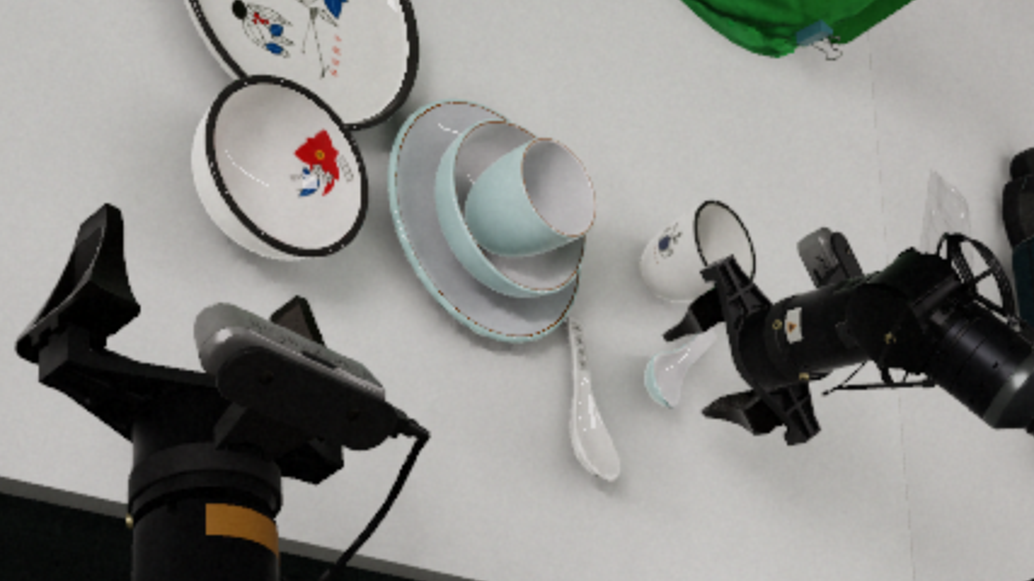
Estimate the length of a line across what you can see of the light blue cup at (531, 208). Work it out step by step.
Real size ≈ 7.1 cm
Edges: (504, 155), (552, 249)
Apparent size = √((552 - 504)² + (249 - 155)²) = 106 px
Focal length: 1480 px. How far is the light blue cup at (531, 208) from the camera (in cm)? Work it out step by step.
Depth = focal length × real size / apparent size = 1480 × 7.1 / 106 = 99.1 cm
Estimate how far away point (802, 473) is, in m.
1.284
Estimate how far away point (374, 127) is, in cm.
100.6
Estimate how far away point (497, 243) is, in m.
1.006
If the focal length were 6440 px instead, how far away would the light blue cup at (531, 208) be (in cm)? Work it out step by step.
Depth = focal length × real size / apparent size = 6440 × 7.1 / 106 = 431.4 cm
